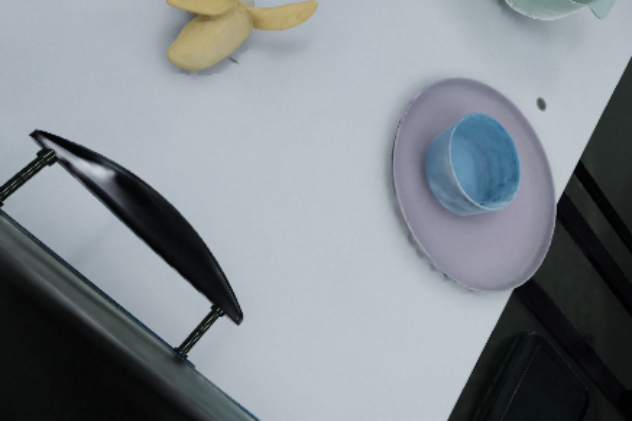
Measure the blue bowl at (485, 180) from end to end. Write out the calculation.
Physical size ≈ 10.7 cm
Endpoints: (452, 126), (494, 211)
Size in the image = √((494 − 452)² + (211 − 126)²) = 95 px
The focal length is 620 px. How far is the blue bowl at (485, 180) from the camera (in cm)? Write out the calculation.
Distance from the camera = focal length × physical size ÷ size in the image = 620 × 10.7 ÷ 95 = 69.8 cm
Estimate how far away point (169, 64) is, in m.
0.560
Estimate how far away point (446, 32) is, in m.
0.786
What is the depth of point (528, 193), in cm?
82.4
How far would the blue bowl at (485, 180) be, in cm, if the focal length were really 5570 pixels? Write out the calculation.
Distance from the camera = focal length × physical size ÷ size in the image = 5570 × 10.7 ÷ 95 = 627.4 cm
